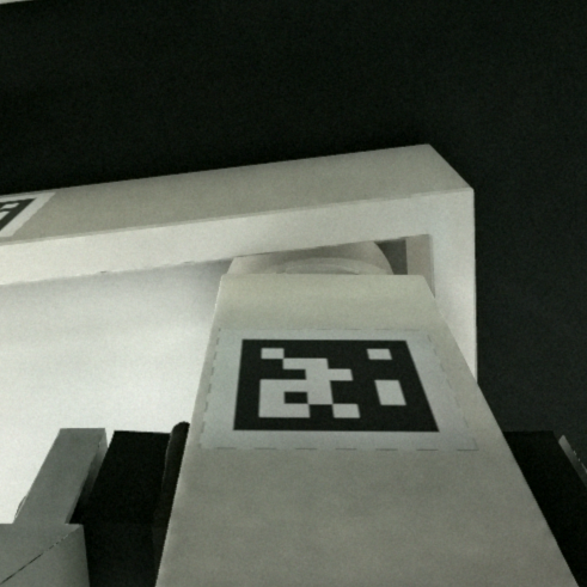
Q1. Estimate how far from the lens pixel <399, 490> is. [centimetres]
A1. 6.1cm

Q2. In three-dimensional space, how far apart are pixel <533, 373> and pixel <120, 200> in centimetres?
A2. 9.1cm

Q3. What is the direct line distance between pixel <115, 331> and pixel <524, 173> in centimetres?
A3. 8.2cm

